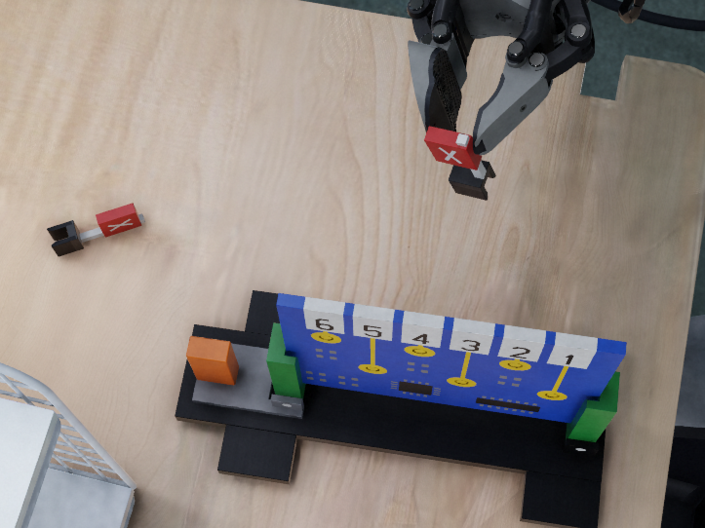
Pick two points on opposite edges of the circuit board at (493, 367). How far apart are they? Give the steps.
True size ≈ 18.0 cm
Endpoints: (283, 338), (607, 383)
Apparent size = √((607 − 283)² + (383 − 338)²) = 327 px
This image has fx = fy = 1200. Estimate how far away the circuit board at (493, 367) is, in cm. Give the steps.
Distance = focal length × true size ÷ apparent size = 1200 × 18.0 ÷ 327 = 66.1 cm
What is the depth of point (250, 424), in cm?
77.2
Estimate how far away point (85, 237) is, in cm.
83.5
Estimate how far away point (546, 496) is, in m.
0.74
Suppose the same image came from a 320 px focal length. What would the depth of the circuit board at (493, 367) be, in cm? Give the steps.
Distance = focal length × true size ÷ apparent size = 320 × 18.0 ÷ 327 = 17.6 cm
